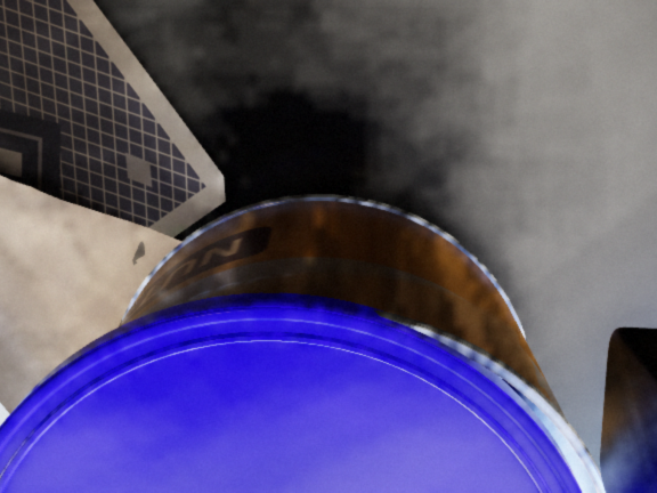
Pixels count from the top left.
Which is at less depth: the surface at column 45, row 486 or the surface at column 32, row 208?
surface at column 45, row 486

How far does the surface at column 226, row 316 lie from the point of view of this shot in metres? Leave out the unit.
0.105

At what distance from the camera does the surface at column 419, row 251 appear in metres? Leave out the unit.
0.145

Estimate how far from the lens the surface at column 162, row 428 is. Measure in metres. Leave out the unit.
0.109

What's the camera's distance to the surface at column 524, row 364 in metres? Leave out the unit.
0.123

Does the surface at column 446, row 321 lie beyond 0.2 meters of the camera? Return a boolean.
False

